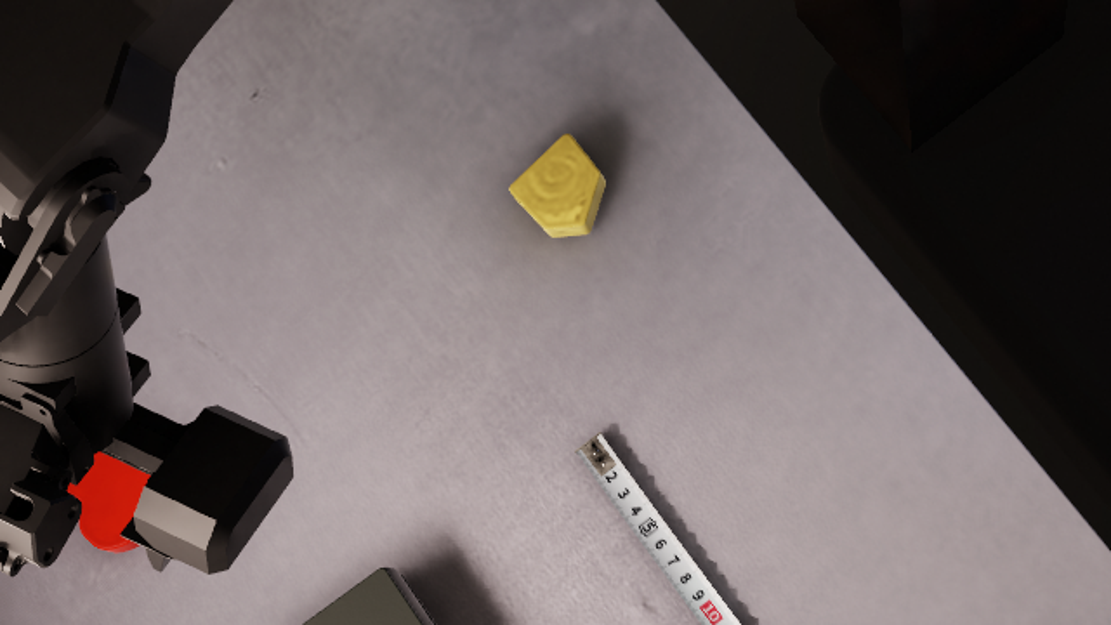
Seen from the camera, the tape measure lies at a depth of thirty-eight inches.
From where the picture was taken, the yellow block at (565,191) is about thirty-nine inches away.
